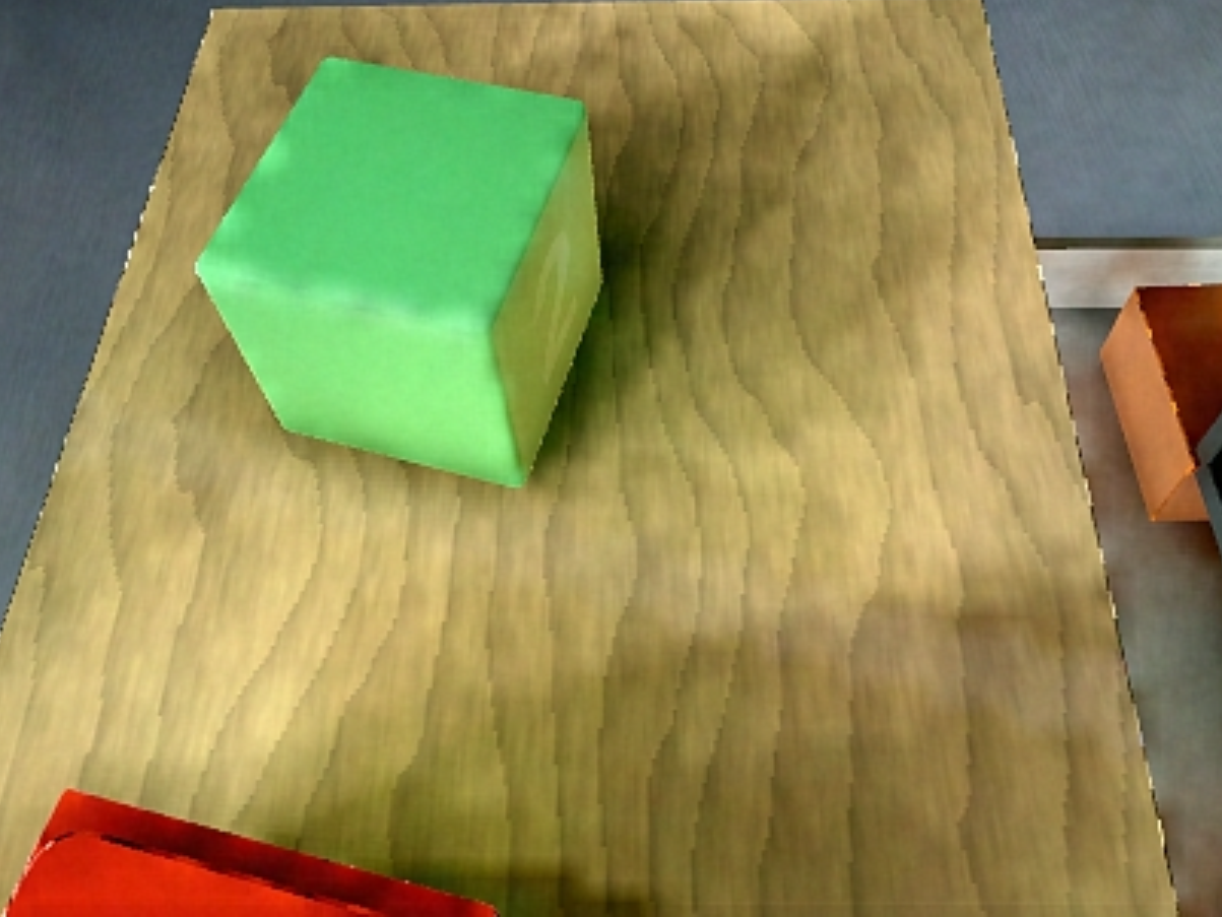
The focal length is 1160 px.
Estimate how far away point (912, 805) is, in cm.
10.4
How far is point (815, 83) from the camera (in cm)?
15.6
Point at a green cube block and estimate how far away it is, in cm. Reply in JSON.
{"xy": [452, 297], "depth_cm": 10.2}
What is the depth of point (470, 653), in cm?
11.4
